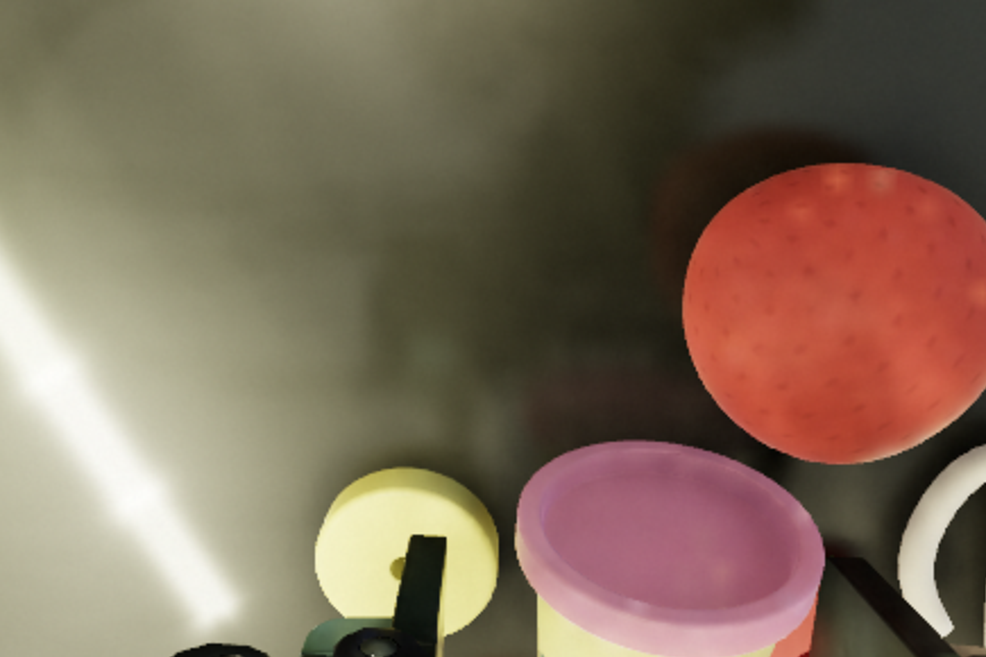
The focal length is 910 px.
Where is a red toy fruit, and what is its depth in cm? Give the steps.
Pixel: (898, 338)
Endpoints: (848, 163), (848, 464)
Size in pixels = 464 − 163 = 301 px
Physical size ≈ 4.4 cm
Depth = focal length × physical size / size in pixels = 910 × 4.4 / 301 = 13.3 cm
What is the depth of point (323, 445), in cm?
18.4
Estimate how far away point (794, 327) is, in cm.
12.5
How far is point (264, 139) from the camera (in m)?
0.160
